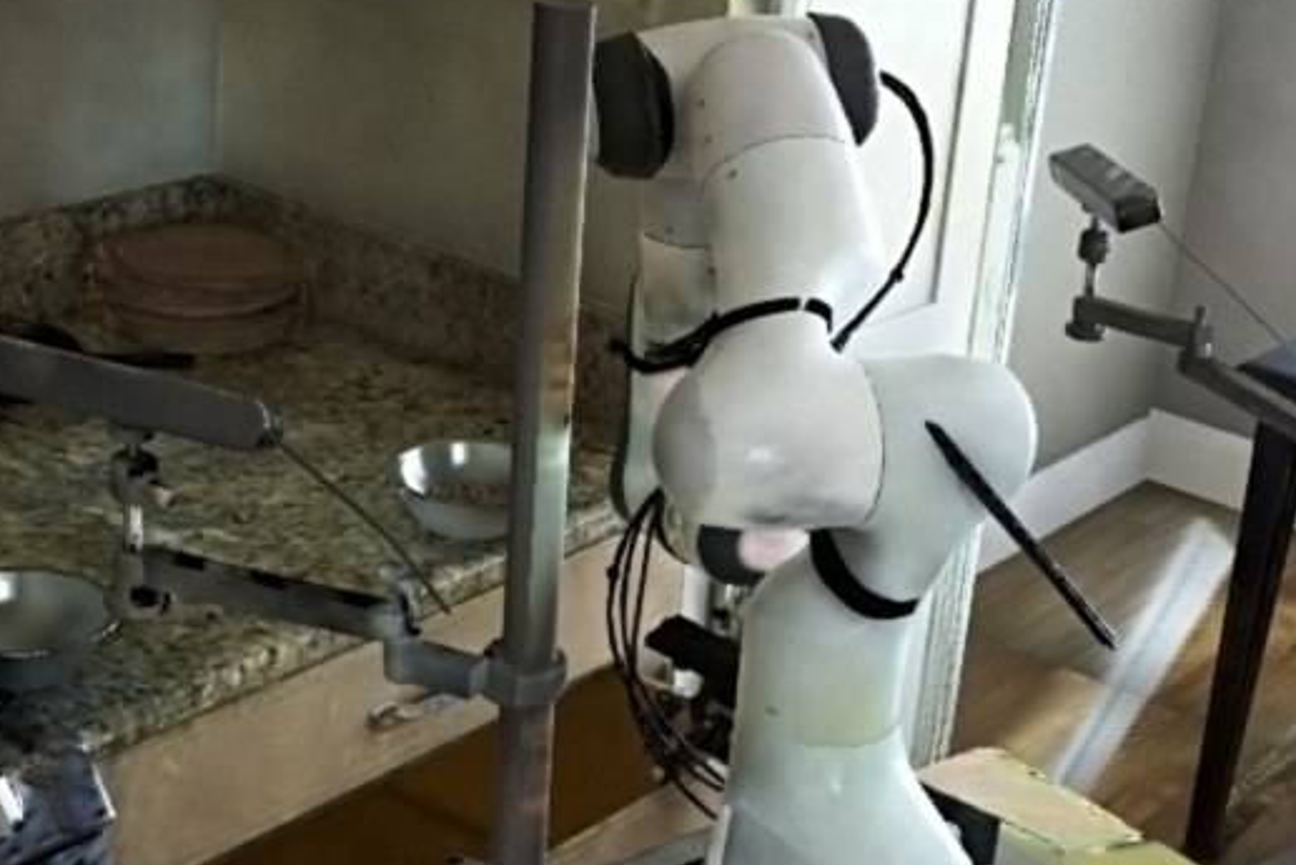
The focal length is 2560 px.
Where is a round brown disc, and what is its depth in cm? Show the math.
Pixel: (169, 269)
Endpoints: (105, 259), (307, 259)
Size in the image = 307 - 105 = 202 px
Actual size ≈ 18.5 cm
Depth = focal length · actual size / size in the image = 2560 · 18.5 / 202 = 234.5 cm
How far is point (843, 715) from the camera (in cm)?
166.4
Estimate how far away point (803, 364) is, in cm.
159.0
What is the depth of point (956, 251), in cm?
266.5
